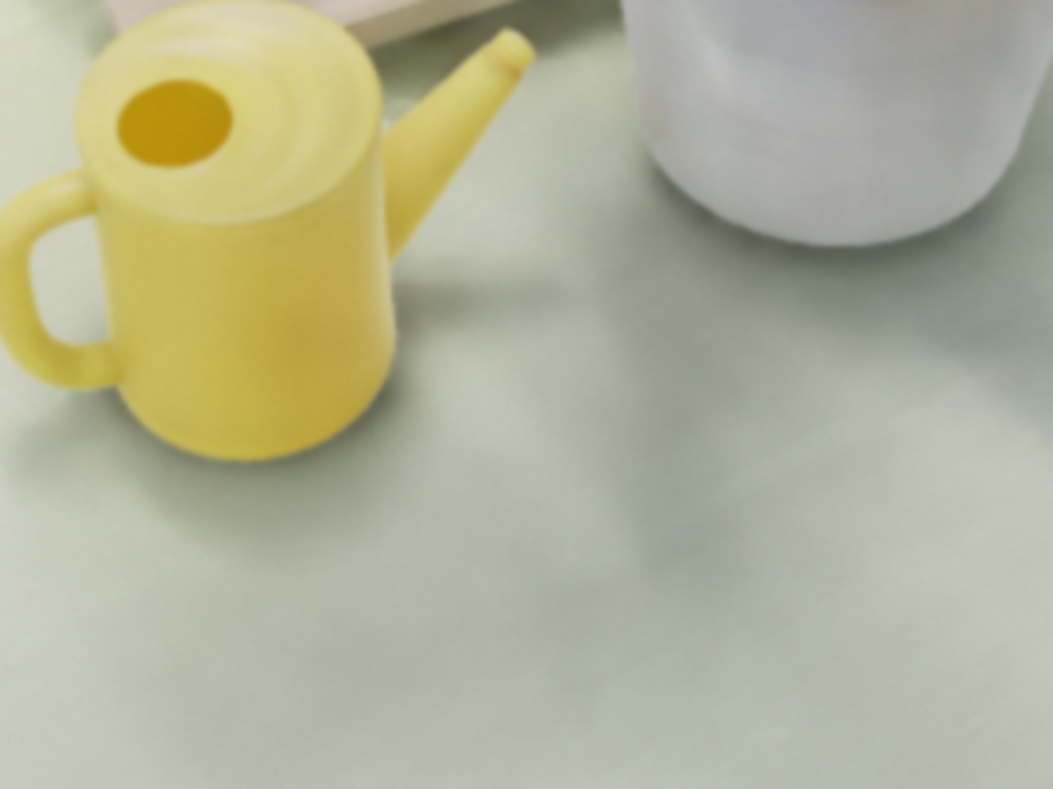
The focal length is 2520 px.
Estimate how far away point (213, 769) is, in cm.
74.6
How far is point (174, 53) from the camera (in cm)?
78.7
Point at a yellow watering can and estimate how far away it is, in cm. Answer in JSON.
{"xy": [271, 358], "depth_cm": 78.4}
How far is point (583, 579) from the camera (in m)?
0.78
